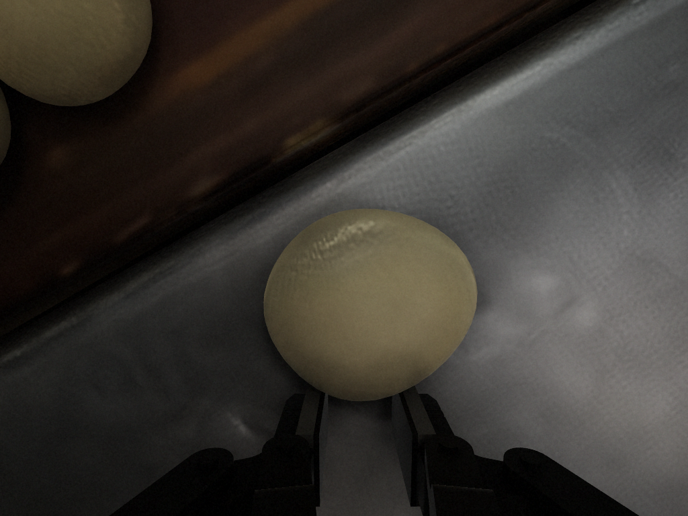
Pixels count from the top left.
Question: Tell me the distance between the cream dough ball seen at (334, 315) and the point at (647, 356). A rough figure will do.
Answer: 5 inches

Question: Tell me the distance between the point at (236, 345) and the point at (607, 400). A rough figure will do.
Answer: 6 inches

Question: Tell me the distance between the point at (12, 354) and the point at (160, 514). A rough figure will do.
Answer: 5 inches

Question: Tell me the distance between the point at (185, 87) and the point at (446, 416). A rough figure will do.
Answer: 6 inches

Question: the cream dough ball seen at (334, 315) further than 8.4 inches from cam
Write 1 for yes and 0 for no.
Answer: 0

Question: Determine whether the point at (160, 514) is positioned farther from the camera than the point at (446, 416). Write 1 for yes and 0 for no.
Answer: 0

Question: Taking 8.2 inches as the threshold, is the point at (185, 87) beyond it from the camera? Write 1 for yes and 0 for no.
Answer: 0

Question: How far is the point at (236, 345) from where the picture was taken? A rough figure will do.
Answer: 6 inches

